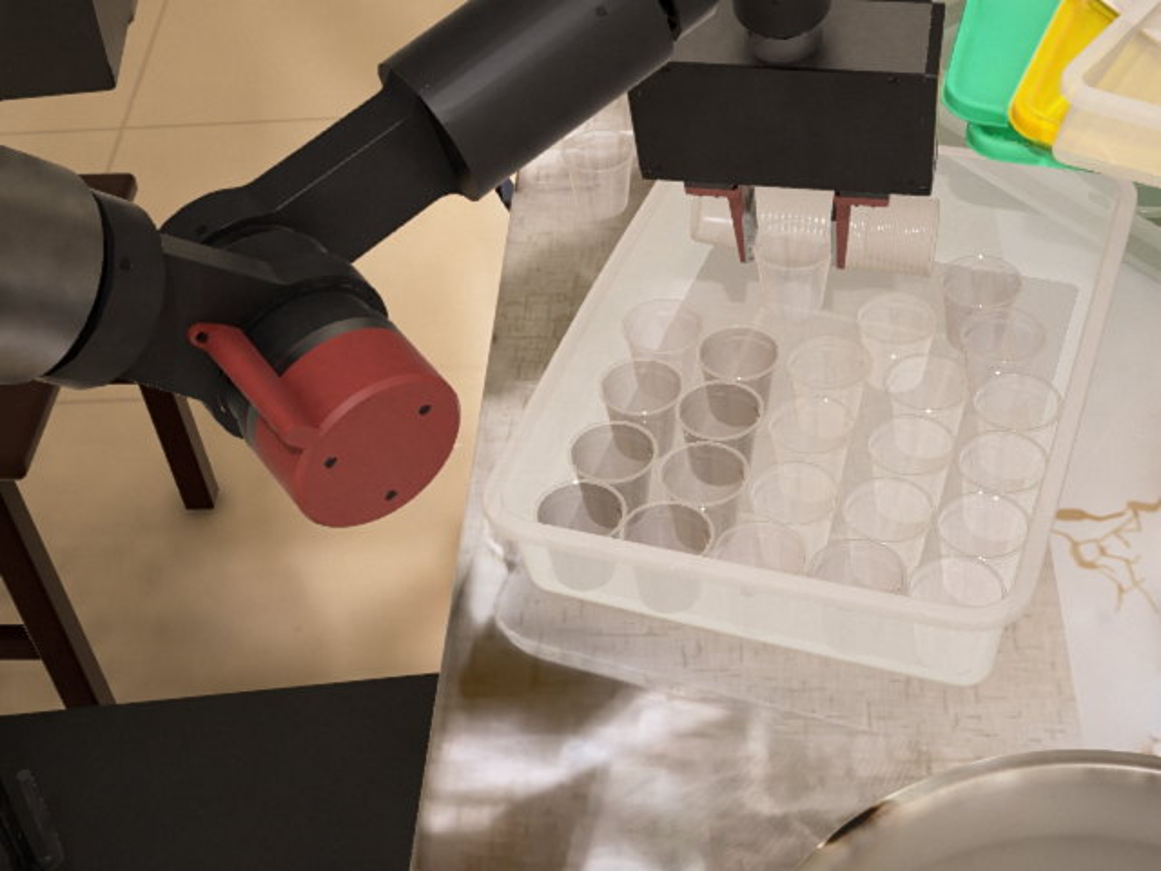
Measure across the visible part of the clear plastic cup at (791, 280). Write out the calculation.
Physical span ~ 5.5 cm
Endpoints: (791, 217), (791, 321)
Span in pixels = 321 - 217 = 104 px
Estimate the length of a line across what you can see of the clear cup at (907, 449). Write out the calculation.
Physical span ~ 4.5 cm
Endpoints: (869, 430), (948, 470)
Span in pixels = sqrt((948 - 869)**2 + (470 - 430)**2) = 89 px
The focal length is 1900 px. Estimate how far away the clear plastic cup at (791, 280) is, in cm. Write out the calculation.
Distance = focal length * physical span / span in pixels = 1900 * 5.5 / 104 = 100.5 cm
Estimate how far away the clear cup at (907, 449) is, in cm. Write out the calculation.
Distance = focal length * physical span / span in pixels = 1900 * 4.5 / 89 = 96.1 cm
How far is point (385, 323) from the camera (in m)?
0.617
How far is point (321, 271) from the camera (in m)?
0.620
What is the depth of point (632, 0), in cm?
66.5
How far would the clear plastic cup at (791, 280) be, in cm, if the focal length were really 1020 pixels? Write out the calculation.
Distance = focal length * physical span / span in pixels = 1020 * 5.5 / 104 = 53.9 cm
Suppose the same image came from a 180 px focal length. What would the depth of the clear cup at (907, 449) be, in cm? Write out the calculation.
Distance = focal length * physical span / span in pixels = 180 * 4.5 / 89 = 9.1 cm
